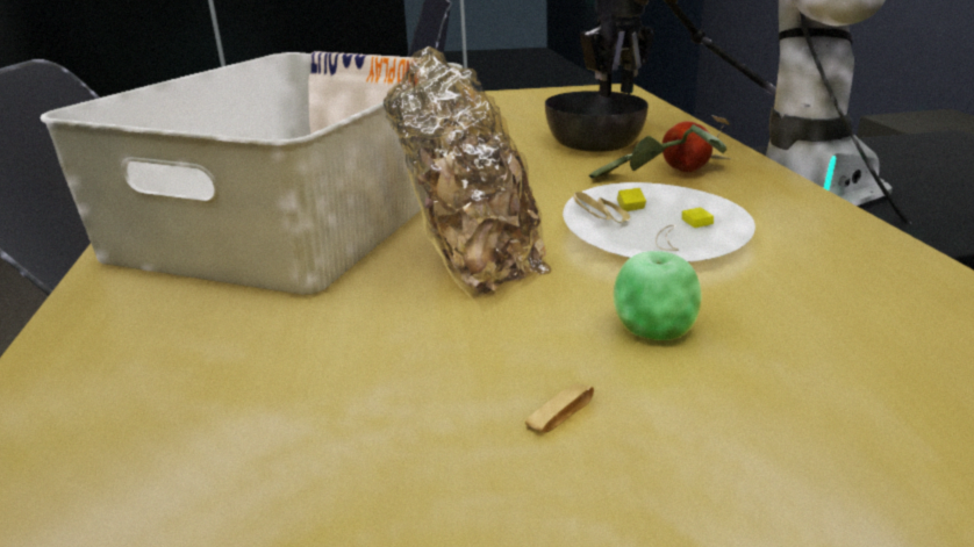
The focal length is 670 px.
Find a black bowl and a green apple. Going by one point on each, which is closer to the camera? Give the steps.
Black bowl: at (625, 121), depth ~ 103.9 cm
Green apple: at (670, 309), depth ~ 55.9 cm
Compare the depths: 55.9 < 103.9
Answer: green apple
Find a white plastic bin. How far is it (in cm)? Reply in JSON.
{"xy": [213, 149], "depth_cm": 59.1}
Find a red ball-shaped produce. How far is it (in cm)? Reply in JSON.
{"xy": [684, 144], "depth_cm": 94.5}
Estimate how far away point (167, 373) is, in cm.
53.2
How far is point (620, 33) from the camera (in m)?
1.004
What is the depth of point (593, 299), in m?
0.649
